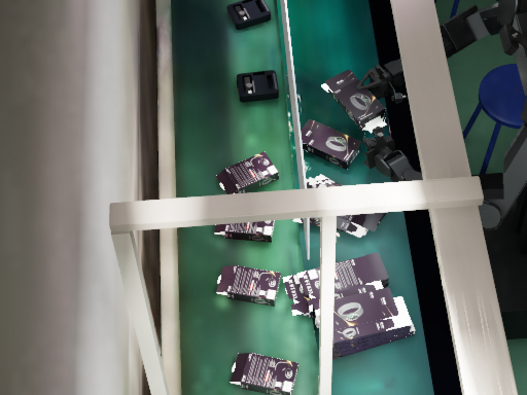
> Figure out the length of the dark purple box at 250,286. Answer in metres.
0.19
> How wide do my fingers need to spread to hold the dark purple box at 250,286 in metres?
0.11
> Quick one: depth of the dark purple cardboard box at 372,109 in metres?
3.72
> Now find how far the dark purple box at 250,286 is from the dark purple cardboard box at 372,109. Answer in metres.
0.69
